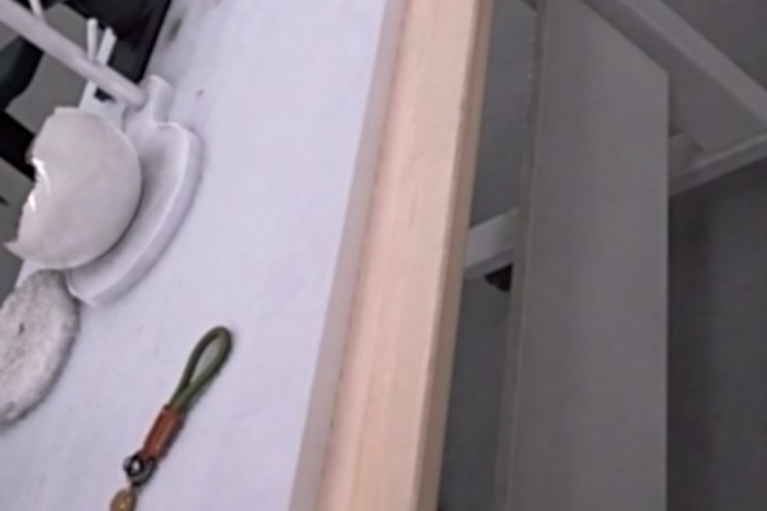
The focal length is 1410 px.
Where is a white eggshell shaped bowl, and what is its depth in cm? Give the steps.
Position in the image: (95, 172)
Edge pixels: (60, 268), (100, 116)
Size in the image = sqrt((100 - 60)^2 + (268 - 116)^2) = 157 px
Real size: about 13.1 cm
Distance = focal length * real size / size in the image = 1410 * 13.1 / 157 = 117.6 cm
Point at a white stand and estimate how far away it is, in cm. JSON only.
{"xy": [167, 170], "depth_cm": 118.3}
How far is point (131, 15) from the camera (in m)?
1.424
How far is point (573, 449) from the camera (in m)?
1.092
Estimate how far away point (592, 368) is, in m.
1.149
